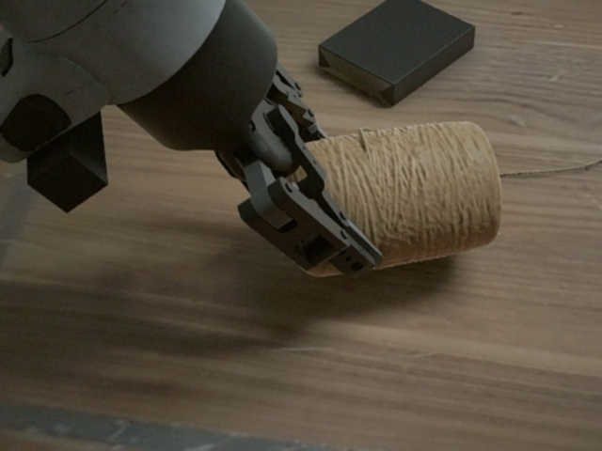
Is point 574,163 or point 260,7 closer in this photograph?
point 574,163

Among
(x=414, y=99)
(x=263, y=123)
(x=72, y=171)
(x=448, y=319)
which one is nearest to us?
(x=72, y=171)

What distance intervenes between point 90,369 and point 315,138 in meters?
0.17

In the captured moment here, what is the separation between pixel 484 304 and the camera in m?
0.62

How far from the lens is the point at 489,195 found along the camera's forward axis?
22.88 inches

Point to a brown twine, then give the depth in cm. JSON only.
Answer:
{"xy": [403, 199], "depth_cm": 57.3}

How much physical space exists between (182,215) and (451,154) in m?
0.18

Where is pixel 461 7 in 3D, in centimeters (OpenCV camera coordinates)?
(11.7, -16.0, 82.4)

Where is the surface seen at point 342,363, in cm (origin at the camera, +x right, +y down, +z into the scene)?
(2.2, 7.3, 59.3)

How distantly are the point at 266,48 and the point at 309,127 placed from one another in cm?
11.2

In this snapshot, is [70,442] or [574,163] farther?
[574,163]

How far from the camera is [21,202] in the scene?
2.265 ft

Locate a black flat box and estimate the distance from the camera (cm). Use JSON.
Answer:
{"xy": [403, 36], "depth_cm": 76.7}

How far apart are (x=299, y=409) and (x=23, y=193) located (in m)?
0.24

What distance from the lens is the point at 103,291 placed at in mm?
635

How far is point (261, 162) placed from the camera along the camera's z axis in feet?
1.69

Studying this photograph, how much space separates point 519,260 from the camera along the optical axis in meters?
0.64

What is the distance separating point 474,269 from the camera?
63.8 centimetres

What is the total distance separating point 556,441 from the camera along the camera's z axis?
554mm
